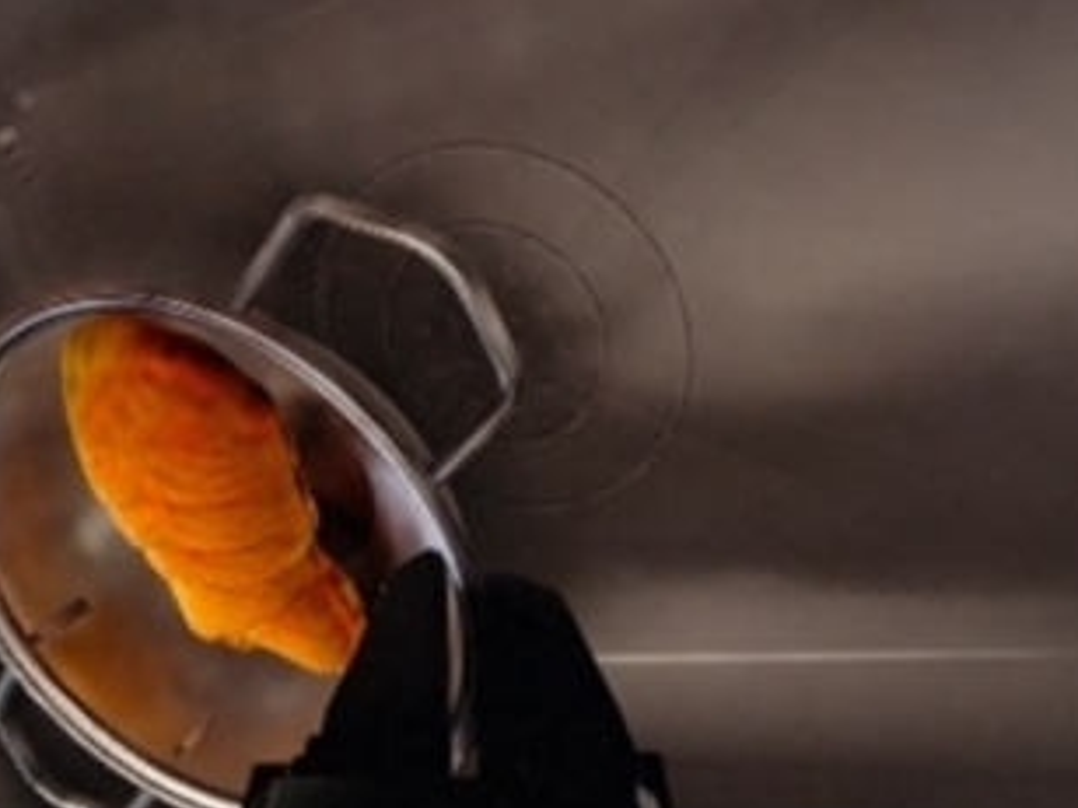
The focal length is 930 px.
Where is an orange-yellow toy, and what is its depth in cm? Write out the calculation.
Location: (197, 498)
Endpoints: (122, 533), (297, 461)
Size in pixels = sqrt((297 - 122)^2 + (533 - 461)^2) = 189 px
True size: about 2.6 cm
Depth = focal length * true size / size in pixels = 930 * 2.6 / 189 = 12.8 cm
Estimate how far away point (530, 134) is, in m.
0.14
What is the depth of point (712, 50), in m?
0.13
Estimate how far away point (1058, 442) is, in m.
0.13
